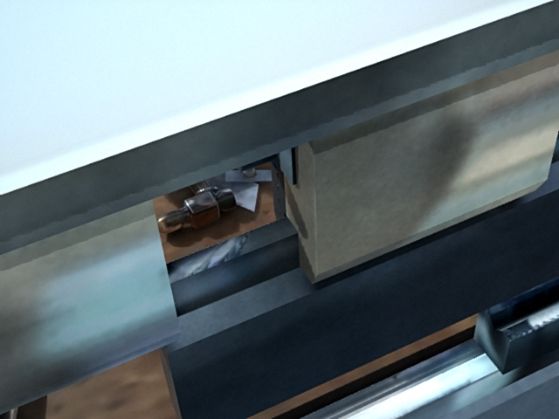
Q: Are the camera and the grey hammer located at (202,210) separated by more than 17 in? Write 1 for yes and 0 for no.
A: 1
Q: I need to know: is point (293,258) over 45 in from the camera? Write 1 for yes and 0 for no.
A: 0
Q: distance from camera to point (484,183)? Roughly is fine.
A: 18 in.
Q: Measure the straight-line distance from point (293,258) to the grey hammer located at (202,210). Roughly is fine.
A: 12 in.
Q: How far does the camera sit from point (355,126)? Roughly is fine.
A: 16 in.
